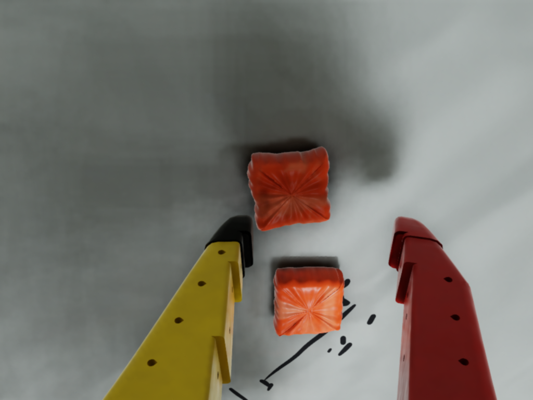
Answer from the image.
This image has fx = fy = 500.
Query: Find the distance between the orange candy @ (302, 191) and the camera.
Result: About 129 millimeters
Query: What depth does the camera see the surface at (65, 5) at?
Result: About 113 millimeters
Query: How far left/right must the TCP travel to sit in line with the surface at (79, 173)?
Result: Left: 59 millimeters
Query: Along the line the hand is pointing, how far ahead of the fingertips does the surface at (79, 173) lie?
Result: About 12 millimeters
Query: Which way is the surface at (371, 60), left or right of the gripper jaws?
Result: Right
